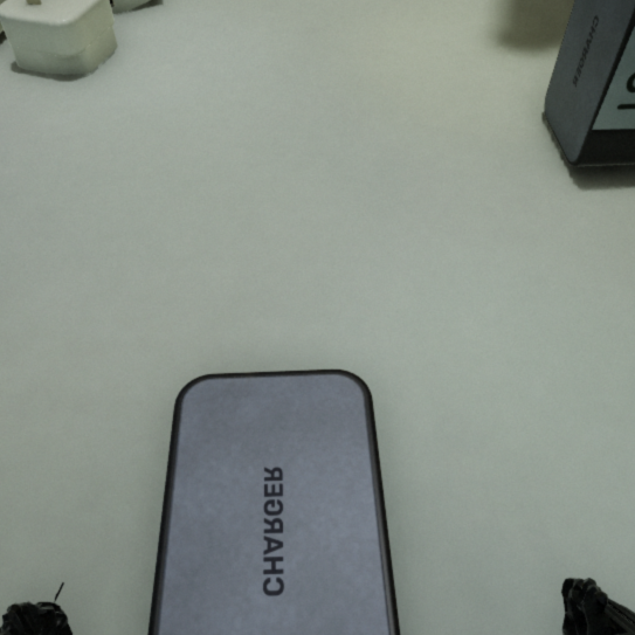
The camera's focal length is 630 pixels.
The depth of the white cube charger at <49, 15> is 245 mm.
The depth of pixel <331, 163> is 223 mm.
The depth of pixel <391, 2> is 302 mm.
